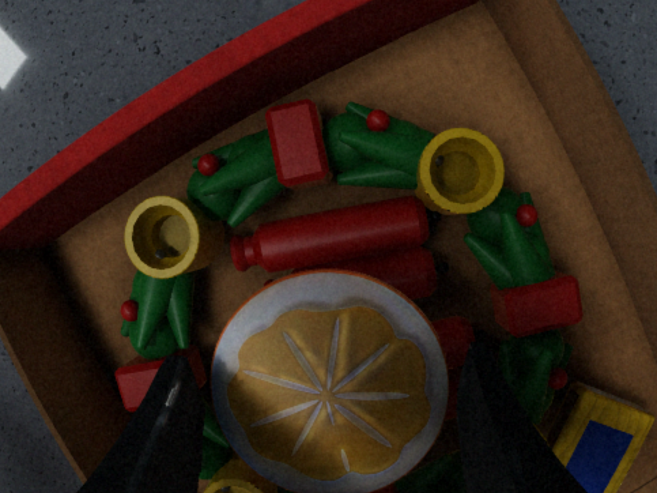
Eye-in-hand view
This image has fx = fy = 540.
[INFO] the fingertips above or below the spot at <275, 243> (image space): Below
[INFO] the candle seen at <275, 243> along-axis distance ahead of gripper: 5 cm
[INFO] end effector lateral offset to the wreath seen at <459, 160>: Right: 4 cm
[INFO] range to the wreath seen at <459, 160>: 16 cm
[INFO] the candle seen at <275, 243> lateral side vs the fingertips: Left
